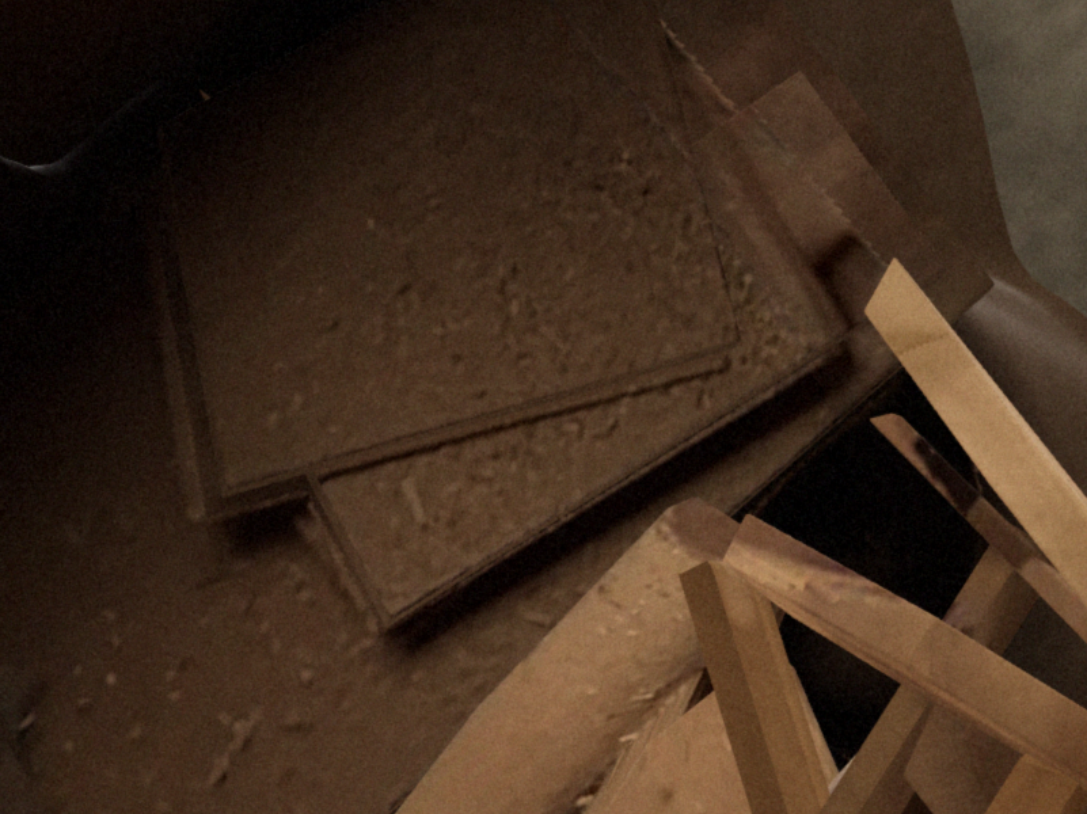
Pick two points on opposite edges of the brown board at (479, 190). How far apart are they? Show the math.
Physical span ≈ 23.2 cm
Edge pixels: (183, 277), (687, 130)
Apparent span = √((687 − 183)² + (277 − 130)²) = 525 px
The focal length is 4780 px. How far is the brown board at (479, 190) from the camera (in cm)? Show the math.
Depth = focal length × physical span / apparent span = 4780 × 23.2 / 525 = 211.2 cm
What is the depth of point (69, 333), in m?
2.061
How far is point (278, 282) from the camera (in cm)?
206.4
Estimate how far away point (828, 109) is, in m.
2.132
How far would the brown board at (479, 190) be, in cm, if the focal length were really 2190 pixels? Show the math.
Depth = focal length × physical span / apparent span = 2190 × 23.2 / 525 = 96.8 cm
